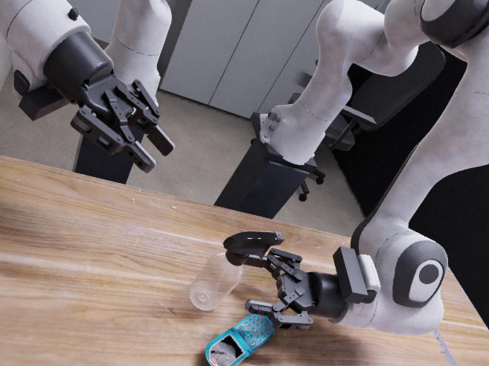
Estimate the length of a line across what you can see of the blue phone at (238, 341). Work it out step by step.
Physical size: about 5.7 cm
Endpoints: (229, 328), (249, 356)
Size in pixels = sqrt((249 - 229)^2 + (356 - 328)^2) = 34 px
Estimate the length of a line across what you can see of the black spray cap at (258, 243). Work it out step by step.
Physical size: about 8.9 cm
Endpoints: (225, 252), (283, 237)
Size in pixels = sqrt((283 - 225)^2 + (252 - 237)^2) = 60 px
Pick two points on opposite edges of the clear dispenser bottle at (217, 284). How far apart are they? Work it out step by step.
Physical size: about 5.7 cm
Endpoints: (200, 271), (229, 293)
Size in pixels = sqrt((229 - 200)^2 + (293 - 271)^2) = 36 px
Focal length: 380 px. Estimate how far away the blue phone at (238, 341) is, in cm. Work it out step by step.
Distance from the camera = focal length * physical size / size in pixels = 380 * 5.7 / 34 = 63.7 cm
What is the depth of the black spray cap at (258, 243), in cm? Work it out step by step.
Distance from the camera = focal length * physical size / size in pixels = 380 * 8.9 / 60 = 56.4 cm
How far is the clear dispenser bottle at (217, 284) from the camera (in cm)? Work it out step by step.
Distance from the camera = focal length * physical size / size in pixels = 380 * 5.7 / 36 = 60.2 cm
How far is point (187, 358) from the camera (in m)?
0.575
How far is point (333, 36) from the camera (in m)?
0.837
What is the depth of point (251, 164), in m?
1.156
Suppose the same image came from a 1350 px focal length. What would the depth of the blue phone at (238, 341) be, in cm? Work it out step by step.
Distance from the camera = focal length * physical size / size in pixels = 1350 * 5.7 / 34 = 226.3 cm
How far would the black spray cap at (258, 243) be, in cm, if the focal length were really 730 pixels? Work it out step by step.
Distance from the camera = focal length * physical size / size in pixels = 730 * 8.9 / 60 = 108.3 cm
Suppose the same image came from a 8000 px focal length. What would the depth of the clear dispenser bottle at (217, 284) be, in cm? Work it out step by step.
Distance from the camera = focal length * physical size / size in pixels = 8000 * 5.7 / 36 = 1266.7 cm
